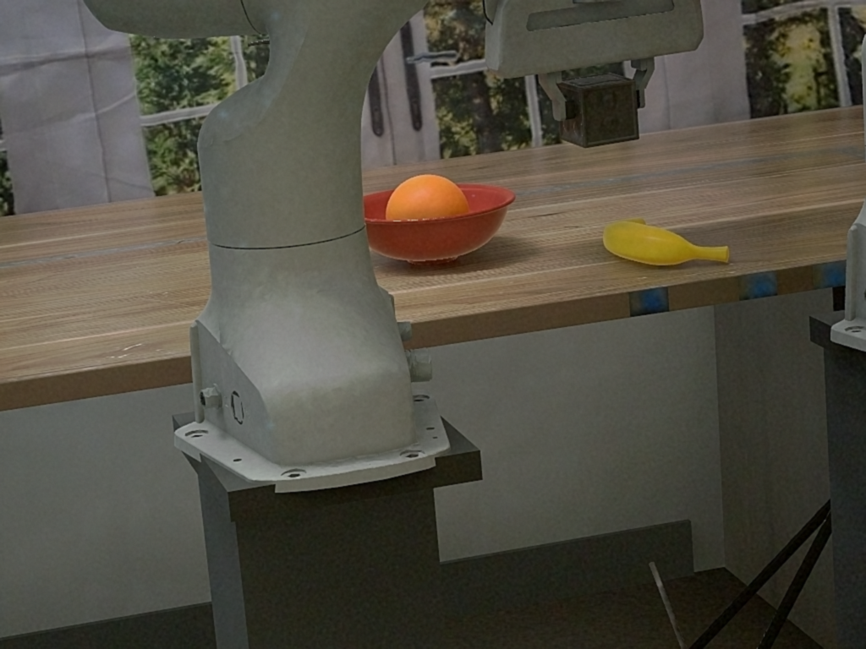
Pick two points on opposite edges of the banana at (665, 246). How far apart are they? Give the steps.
Actual size ≈ 3.1 cm
Edges: (661, 265), (669, 231)
Apparent size = √((669 − 661)² + (265 − 231)²) = 35 px
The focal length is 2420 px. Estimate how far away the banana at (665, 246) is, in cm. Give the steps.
Depth = focal length × actual size / apparent size = 2420 × 3.1 / 35 = 214.3 cm
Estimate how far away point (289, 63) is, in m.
1.59
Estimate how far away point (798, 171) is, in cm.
252.7
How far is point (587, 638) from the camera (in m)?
3.61
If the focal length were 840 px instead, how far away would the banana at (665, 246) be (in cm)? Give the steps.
Depth = focal length × actual size / apparent size = 840 × 3.1 / 35 = 74.4 cm
